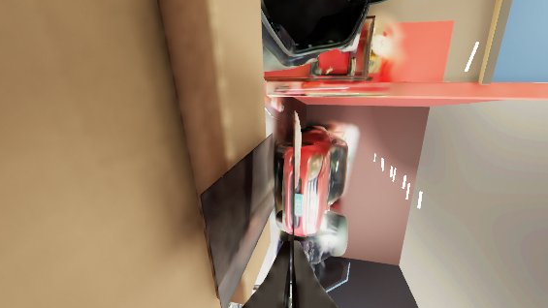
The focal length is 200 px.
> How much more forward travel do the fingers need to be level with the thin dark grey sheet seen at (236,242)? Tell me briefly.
2.9 cm forward.
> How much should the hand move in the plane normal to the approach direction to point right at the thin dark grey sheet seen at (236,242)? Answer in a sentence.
It's 3.9 cm to the left and 2.4 cm down in the gripper's frame.
